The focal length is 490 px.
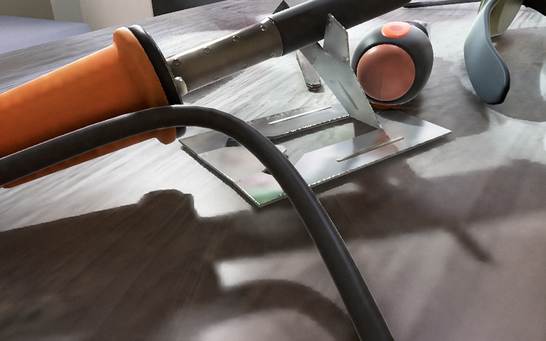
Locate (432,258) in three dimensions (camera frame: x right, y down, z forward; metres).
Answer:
(0.036, 0.020, 0.109)

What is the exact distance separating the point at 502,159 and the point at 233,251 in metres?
0.09

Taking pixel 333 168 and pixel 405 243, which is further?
pixel 333 168

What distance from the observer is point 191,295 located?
10.0 cm

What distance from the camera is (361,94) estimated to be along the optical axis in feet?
0.54

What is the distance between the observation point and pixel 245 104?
0.20 metres

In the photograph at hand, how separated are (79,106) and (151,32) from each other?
0.792 feet

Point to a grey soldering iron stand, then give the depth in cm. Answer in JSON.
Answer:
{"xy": [403, 126], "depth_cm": 17.1}

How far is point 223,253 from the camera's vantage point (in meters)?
0.11

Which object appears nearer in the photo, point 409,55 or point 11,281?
point 11,281

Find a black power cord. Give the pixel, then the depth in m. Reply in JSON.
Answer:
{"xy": [337, 257], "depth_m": 0.087}

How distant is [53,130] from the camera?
0.11m

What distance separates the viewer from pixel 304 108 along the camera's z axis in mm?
190

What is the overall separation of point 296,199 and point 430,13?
1.073ft

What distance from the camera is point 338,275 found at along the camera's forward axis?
86 mm

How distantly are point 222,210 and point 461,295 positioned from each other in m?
0.06

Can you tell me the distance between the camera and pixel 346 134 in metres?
0.17

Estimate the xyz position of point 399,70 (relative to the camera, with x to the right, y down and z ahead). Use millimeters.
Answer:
(46, -36, 175)
